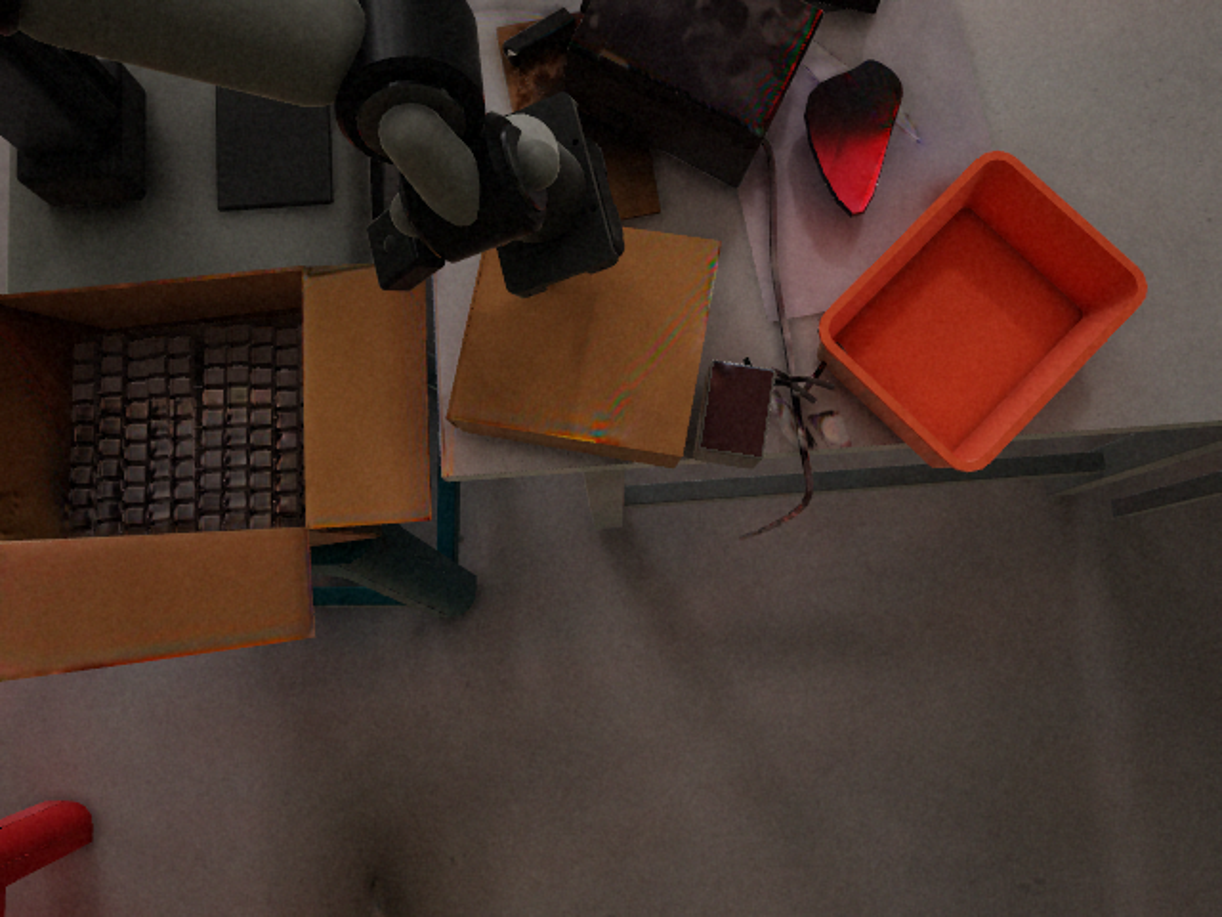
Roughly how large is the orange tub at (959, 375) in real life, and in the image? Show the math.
True size ≈ 18.5 cm
Opposite edges: (878, 418), (1076, 210)
Size in pixels = sqrt((1076 - 878)^2 + (418 - 210)^2) = 287 px
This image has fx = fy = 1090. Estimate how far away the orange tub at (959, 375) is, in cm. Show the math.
Depth = focal length * true size / size in pixels = 1090 * 18.5 / 287 = 70.3 cm
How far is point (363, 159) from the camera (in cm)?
144.5
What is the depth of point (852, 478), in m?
1.343
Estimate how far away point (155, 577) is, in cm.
89.0
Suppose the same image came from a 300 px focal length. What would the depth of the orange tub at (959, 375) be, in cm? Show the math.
Depth = focal length * true size / size in pixels = 300 * 18.5 / 287 = 19.3 cm
